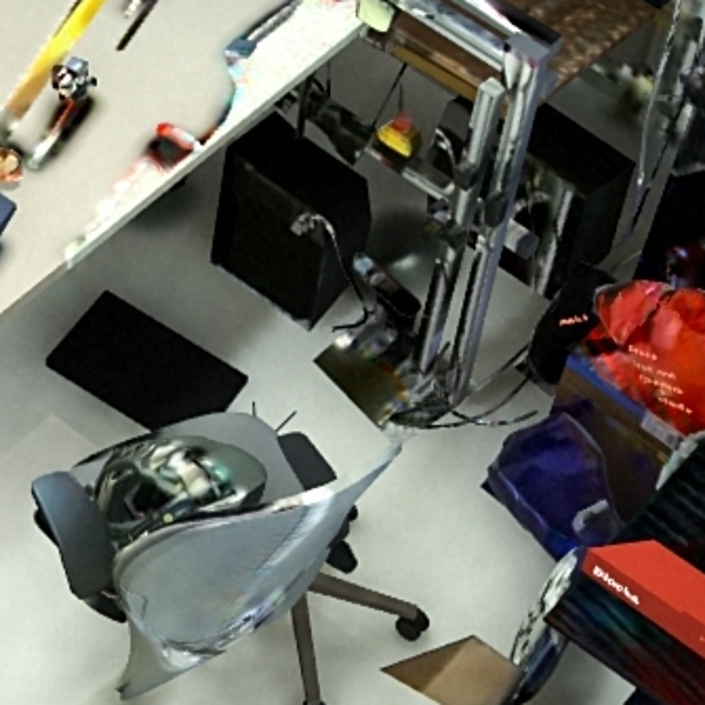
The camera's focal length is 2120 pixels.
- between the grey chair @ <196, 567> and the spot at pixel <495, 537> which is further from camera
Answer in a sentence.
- The spot at pixel <495, 537> lies farther out.
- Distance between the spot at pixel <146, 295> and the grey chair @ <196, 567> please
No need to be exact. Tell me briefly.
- Close to 5 ft.
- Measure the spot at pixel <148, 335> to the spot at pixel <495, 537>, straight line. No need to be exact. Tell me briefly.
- Straight line: 3 ft.
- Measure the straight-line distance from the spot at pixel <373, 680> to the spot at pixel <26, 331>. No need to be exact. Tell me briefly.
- ~4 ft
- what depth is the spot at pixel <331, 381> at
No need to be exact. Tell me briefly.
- Close to 17 ft.
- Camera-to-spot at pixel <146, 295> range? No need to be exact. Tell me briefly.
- 17 ft.
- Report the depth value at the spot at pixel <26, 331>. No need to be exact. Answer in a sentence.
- I'd estimate 17 ft.
